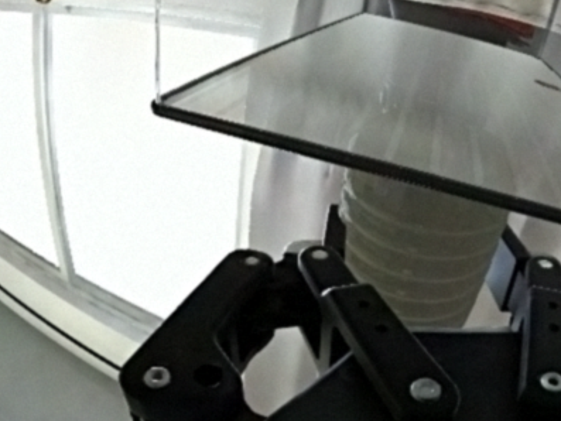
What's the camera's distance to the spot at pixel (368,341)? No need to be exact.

approximately 3 inches

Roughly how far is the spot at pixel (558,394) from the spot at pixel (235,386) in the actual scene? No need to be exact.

approximately 2 inches

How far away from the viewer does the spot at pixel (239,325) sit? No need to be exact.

approximately 5 inches

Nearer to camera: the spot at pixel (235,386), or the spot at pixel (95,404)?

the spot at pixel (235,386)

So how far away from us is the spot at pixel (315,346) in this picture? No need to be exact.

approximately 5 inches

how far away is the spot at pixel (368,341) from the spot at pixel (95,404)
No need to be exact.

approximately 79 inches

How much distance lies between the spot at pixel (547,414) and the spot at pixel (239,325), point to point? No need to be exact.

approximately 3 inches

